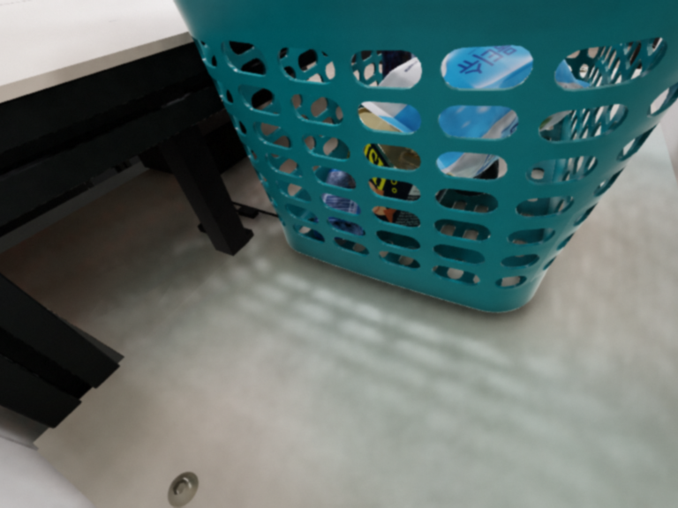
In this picture, how far from the camera is the teal basket at (326, 24)?
Looks like 11.1 cm.
what is distance of the spot at pixel (416, 37) to the camera
The spot at pixel (416, 37) sits about 10.0 cm away.
Depth to the spot at pixel (412, 423), please.
Approximately 15.8 cm.
Between the spot at pixel (297, 101) and the spot at pixel (486, 311), which is further from where the shot was taken?
the spot at pixel (297, 101)
Between the spot at pixel (297, 101) and the teal basket at (326, 24), how far is it?
About 44.4 cm, straight-line.
How far does the spot at pixel (2, 74) lie from the point of view of this shot?
Maybe 15.1 cm.
How far does the spot at pixel (46, 150) lie from the point of view of this shot?
Roughly 16.3 cm.
How far off is the spot at pixel (430, 381) from whoever took this picture?
17.2 cm from the camera.
